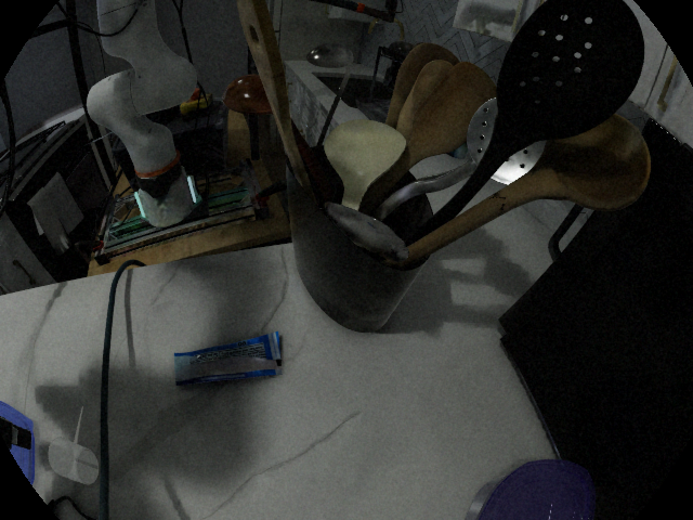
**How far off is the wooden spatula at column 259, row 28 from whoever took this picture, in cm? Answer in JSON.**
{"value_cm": 11.2}

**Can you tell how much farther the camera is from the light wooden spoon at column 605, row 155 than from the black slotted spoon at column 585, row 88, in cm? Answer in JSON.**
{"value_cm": 2.1}

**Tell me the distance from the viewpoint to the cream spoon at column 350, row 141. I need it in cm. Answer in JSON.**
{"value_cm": 26.3}

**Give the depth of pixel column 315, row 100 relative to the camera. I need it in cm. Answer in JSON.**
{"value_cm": 92.1}

